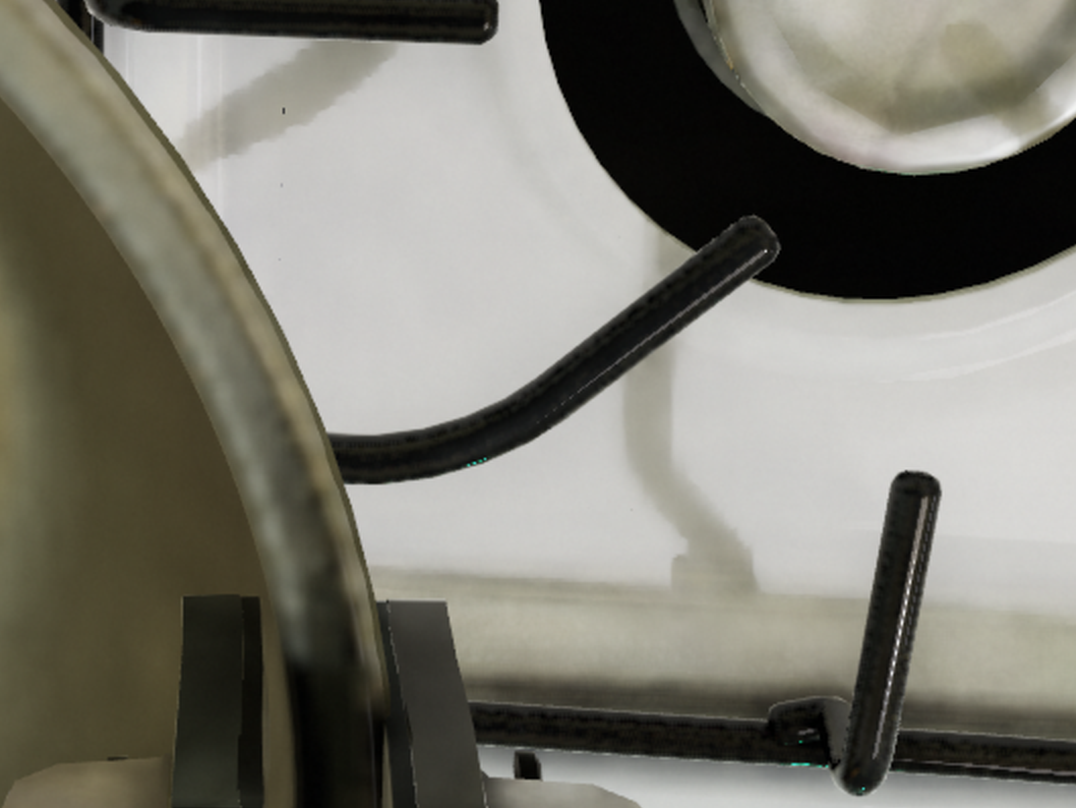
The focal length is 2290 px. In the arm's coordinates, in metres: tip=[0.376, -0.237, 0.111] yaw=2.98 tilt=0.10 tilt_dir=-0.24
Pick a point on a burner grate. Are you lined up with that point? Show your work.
Burner grate: at (865, 733)
Spot straight below the gripper: (368, 183)
Error right in the image ≈ 0.070 m
Error up in the image ≈ -0.059 m
Image right, in the arm's axes = (cos(yaw), sin(yaw)) = (cos(2.98), sin(2.98)) = (-0.987, 0.161)
Image up, in the arm's axes = (-sin(yaw), cos(yaw)) = (-0.161, -0.987)
Move = error right × image right + error up × image up = 0.070 × (-0.987, 0.161) + (-0.059) × (-0.161, -0.987) = (-0.060, 0.070) m
Goal = tip + move = (0.376, -0.237) + (-0.060, 0.070) = (0.316, -0.167) m
Distance to move = √((-0.060)² + 0.070²) = 0.092 m
Lined up (within 0.02 m)? 0.092 ≥ 0.02, so no
